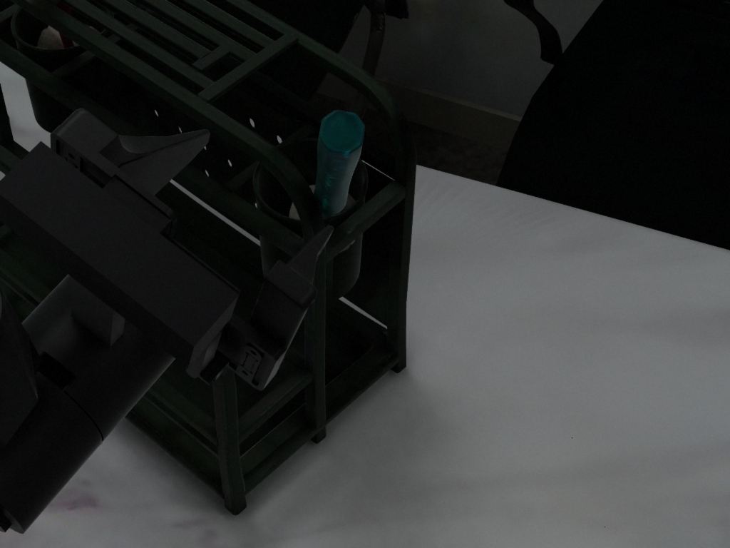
[request] For this image, determine the depth of pixel (361,168). Measure in centimetres.
[reply] 83.9
[request] Would pixel (490,127) be farther from the viewpoint than pixel (421,415)?
[reply] Yes
[request] Which one is more in the foreground, pixel (649,289) or pixel (644,170)?
[reply] pixel (649,289)
[request] In terms of distance to the camera, which is greater: pixel (60,461) or pixel (602,413)?
[reply] pixel (602,413)
[request] Determine the distance from pixel (421,415) to pixel (361,168). Measure in centimetres.
[reply] 21.7
